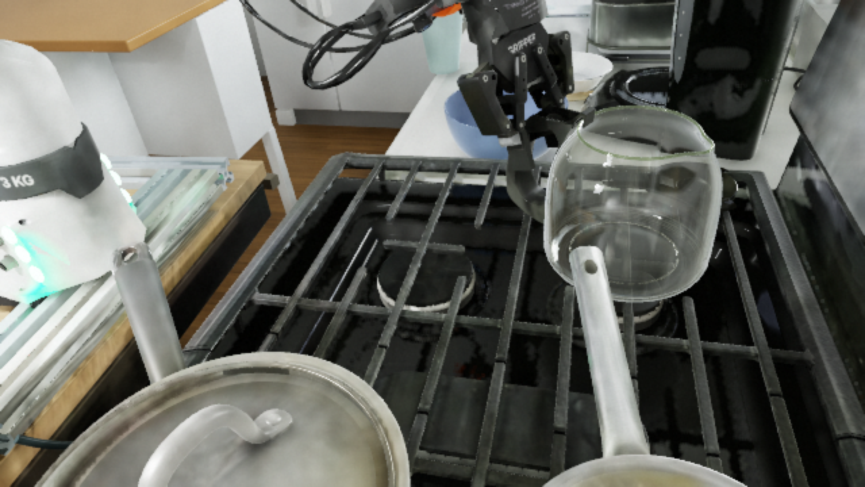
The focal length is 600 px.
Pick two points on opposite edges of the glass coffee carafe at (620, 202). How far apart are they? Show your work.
Real size ~ 20.2 cm
Opposite edges: (513, 201), (721, 204)
Apparent size = sqrt((721 - 513)**2 + (204 - 201)**2) = 208 px
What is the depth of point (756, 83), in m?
0.728
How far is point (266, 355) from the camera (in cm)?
37.3
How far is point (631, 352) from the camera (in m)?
0.484
